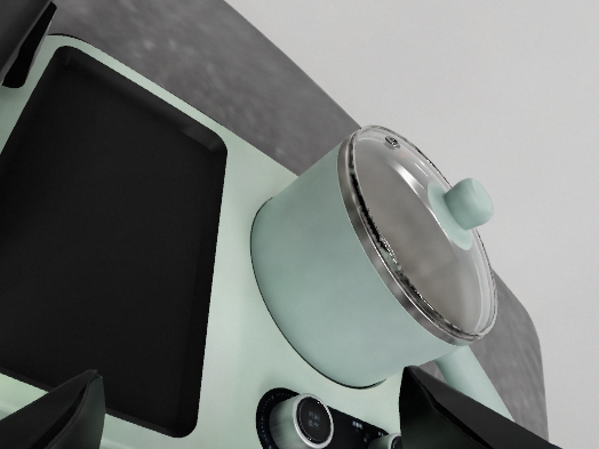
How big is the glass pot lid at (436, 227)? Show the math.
Physical span ≈ 15.5 cm
Edges: (374, 124), (494, 323)
Span in the image = √((494 - 374)² + (323 - 124)²) = 232 px
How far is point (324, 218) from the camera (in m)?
0.33
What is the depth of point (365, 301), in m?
0.32
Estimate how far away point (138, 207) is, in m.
0.34
